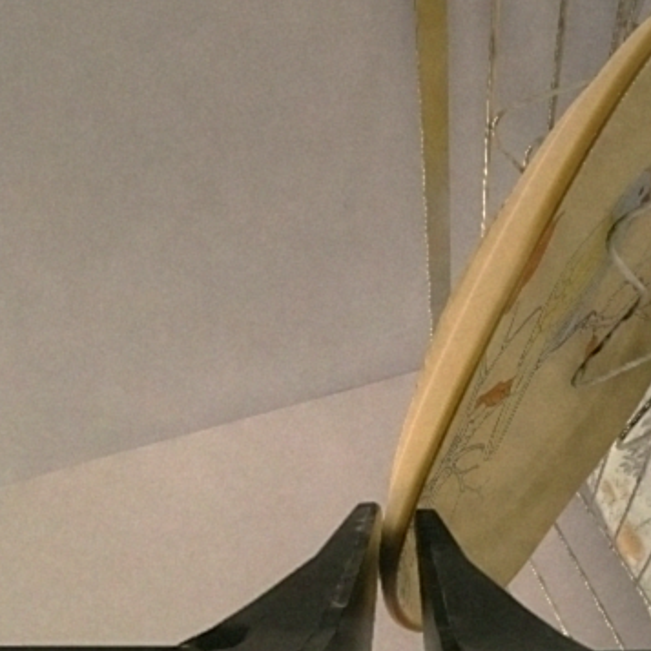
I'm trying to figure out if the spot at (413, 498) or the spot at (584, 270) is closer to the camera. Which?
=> The spot at (413, 498).
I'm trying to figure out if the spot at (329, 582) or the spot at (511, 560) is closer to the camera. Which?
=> The spot at (329, 582).
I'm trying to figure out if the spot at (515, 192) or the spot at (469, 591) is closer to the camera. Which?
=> The spot at (469, 591).
